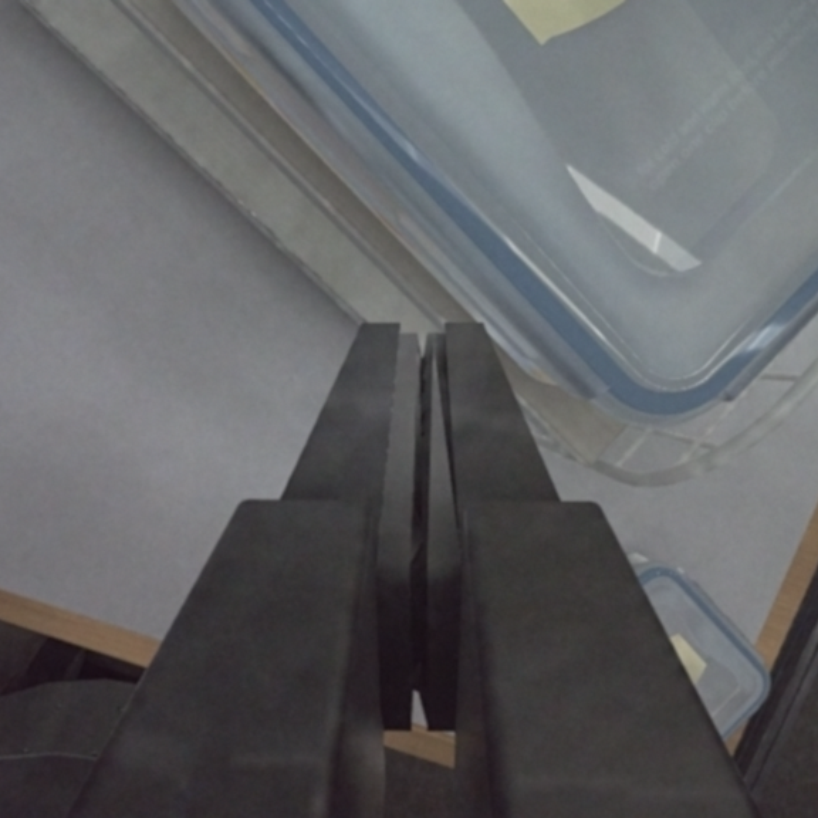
Query: Compute the displacement from the fingertips to the spot at (457, 14) in the end-effector frame. (Unit: inches) Format: JSON Use signs: + is left and up and forward.
Result: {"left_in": -0.2, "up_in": 1.7, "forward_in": 2.6}
Query: Is the spot at (740, 244) to your left, gripper-wise? Format: JSON
Result: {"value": false}
Query: Measure the sideways offset of the spot at (810, 171) from the jaws. (Unit: inches) Format: JSON Count left as positive.
Result: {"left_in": -3.1}
Query: The spot at (810, 171) — depth (inches)? Format: JSON
Result: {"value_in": 5.0}
Query: Tell me whether the hand should shift up or down, as the wrist camera sees it, to point at the spot at (810, 171). Format: JSON
Result: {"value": "up"}
Query: Is the spot at (740, 244) still farther away than 5 in along the line the tool tip is pointing? Format: JSON
Result: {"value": false}
